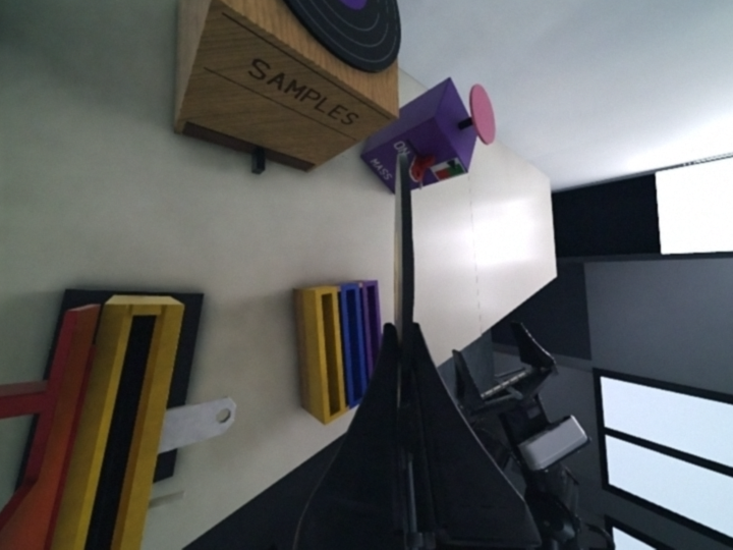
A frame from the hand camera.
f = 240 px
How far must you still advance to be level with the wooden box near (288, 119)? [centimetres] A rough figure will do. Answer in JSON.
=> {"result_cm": 20}
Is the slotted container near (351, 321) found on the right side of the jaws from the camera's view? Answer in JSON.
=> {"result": false}
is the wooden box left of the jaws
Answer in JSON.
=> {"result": true}
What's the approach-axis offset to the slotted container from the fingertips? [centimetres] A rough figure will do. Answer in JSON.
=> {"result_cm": 15}
